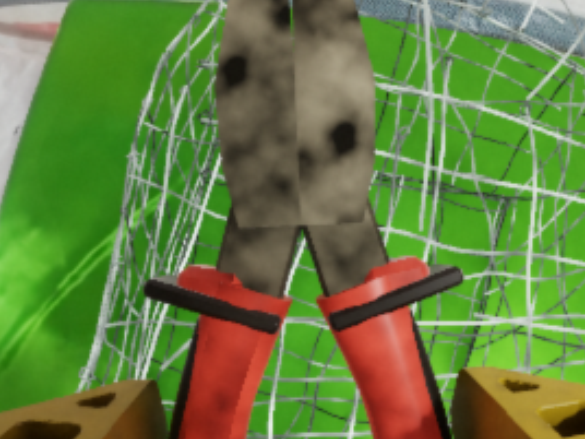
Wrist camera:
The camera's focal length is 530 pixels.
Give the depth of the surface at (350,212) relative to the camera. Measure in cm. Its depth is about 8.6 centimetres.
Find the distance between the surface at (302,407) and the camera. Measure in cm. Approximately 36.6 centimetres.
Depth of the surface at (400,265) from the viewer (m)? 0.085 metres.
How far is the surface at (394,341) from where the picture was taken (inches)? 3.3 inches.
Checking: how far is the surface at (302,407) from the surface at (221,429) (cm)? It comes to 30.0 centimetres.
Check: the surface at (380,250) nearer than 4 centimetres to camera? No.
